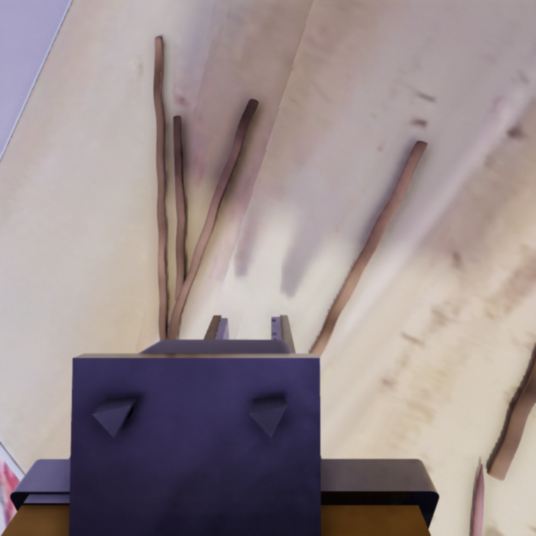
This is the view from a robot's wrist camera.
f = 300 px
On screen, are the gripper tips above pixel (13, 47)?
no

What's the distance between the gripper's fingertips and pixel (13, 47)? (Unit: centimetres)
roughly 25.3 centimetres

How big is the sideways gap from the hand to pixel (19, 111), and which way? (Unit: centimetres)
left 18.2 centimetres

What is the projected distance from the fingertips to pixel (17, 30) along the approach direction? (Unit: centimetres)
roughly 13.1 centimetres

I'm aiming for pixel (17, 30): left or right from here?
left

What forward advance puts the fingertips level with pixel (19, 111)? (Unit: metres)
roughly 0.142 metres

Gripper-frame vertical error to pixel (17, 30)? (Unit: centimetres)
up 14.8 centimetres

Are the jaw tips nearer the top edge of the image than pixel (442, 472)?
yes

